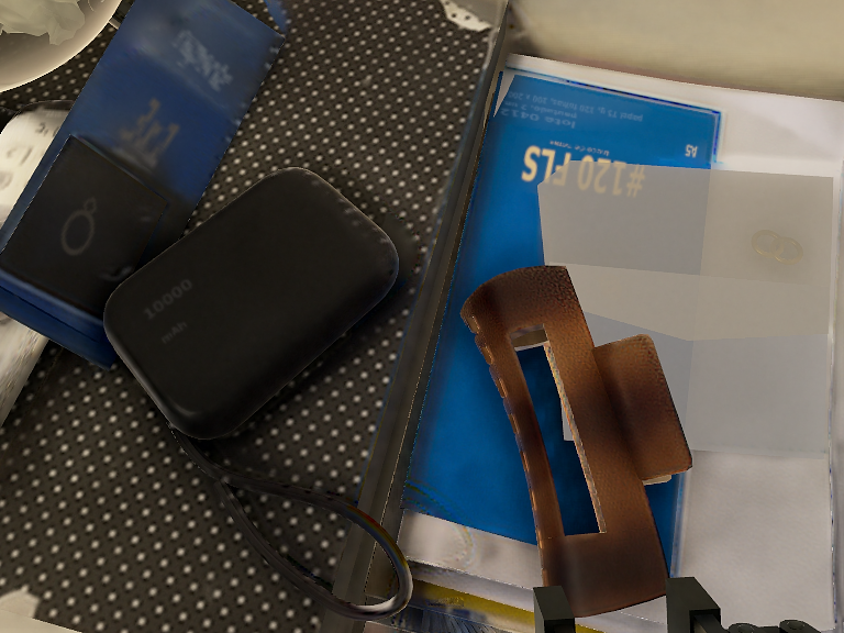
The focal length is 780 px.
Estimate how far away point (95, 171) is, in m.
0.253
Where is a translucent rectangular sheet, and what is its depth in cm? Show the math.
Position in the image: (722, 255)
Edges: (542, 244), (830, 263)
Size in pixels = sqrt((830 - 542)**2 + (263 - 244)**2) = 289 px
Physical size ~ 10.4 cm
Distance from the camera = focal length * physical size / size in pixels = 780 * 10.4 / 289 = 28.1 cm
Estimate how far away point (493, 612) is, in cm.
25.9
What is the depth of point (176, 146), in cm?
27.3
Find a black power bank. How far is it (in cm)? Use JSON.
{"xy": [280, 289], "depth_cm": 23.6}
